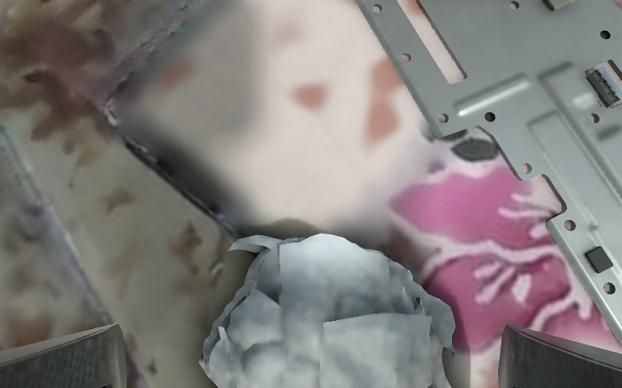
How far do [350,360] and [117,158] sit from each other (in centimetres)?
7.8

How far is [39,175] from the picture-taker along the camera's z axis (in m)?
0.123

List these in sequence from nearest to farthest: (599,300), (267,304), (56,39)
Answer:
(267,304)
(599,300)
(56,39)

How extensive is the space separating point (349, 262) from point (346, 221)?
26 millimetres

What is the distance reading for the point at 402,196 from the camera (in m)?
0.122

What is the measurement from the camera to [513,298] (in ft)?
0.376

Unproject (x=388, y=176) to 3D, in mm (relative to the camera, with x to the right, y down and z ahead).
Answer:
(20, -4, 123)

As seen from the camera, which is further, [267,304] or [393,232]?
[393,232]

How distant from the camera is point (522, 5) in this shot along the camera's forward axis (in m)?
0.137

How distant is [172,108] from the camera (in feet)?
0.423

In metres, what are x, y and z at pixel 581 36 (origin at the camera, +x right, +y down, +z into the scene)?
(0.075, -0.043, 0.134)

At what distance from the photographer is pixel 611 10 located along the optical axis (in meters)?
0.136

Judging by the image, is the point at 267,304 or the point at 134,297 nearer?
the point at 267,304

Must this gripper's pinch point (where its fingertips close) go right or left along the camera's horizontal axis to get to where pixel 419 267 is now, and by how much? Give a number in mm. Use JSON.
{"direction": "right", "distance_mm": 26}

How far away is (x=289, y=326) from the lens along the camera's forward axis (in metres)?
0.089

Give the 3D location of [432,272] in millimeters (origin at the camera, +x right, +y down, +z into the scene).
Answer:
(29, 19, 116)

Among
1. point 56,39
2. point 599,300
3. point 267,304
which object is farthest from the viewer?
point 56,39

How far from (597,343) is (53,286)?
12.8 cm

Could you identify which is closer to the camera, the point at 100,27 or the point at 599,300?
the point at 599,300

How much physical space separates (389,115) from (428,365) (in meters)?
0.065

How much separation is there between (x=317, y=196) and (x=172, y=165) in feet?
0.125

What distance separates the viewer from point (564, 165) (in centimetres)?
12.2

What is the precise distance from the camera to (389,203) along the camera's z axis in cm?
12.1

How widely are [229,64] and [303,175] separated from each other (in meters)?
0.038

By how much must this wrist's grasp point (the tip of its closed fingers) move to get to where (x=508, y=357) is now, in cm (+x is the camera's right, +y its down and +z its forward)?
(3.6, -0.2, -0.5)

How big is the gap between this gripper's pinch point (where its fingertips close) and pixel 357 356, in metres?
0.011
